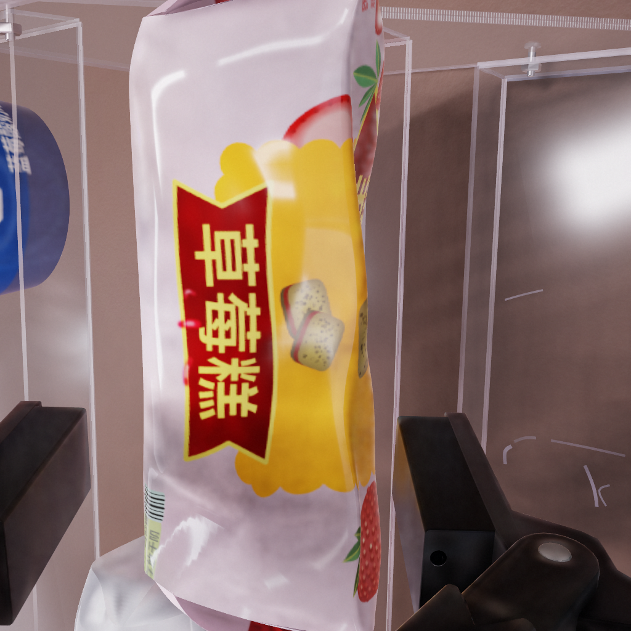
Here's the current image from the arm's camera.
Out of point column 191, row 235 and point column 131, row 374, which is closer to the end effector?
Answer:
point column 191, row 235
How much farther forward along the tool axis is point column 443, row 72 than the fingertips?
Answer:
about 17.8 cm
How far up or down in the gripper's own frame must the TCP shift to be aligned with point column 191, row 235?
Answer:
up 4.5 cm
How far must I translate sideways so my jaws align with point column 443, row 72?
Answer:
right 7.1 cm
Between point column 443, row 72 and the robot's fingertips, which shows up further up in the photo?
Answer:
point column 443, row 72
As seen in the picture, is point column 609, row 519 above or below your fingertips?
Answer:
below
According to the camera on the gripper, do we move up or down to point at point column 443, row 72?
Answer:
up
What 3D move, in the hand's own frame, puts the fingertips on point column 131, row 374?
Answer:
left 10.5 cm, down 9.7 cm, forward 29.7 cm
